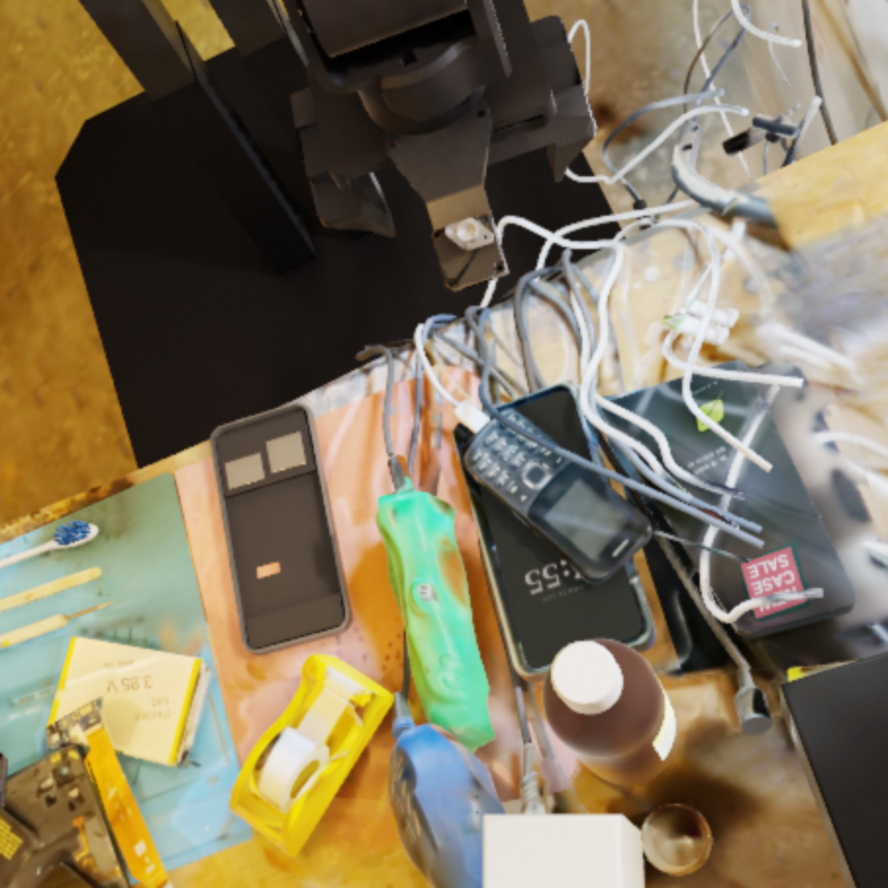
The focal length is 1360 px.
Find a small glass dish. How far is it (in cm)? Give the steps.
Location: (667, 826)
Edges: (641, 839), (711, 839)
Apparent span = 711 - 641 = 70 px
Actual span ≈ 3.5 cm
Depth = focal length × actual span / apparent span = 1360 × 3.5 / 70 = 68.0 cm
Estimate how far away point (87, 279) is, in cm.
167.3
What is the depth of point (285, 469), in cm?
84.5
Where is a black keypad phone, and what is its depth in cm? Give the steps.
Location: (559, 506)
Edges: (458, 408), (629, 560)
Apparent span = √((629 - 458)² + (560 - 408)²) = 229 px
Actual span ≈ 13.7 cm
Depth = focal length × actual span / apparent span = 1360 × 13.7 / 229 = 81.4 cm
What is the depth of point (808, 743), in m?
0.640
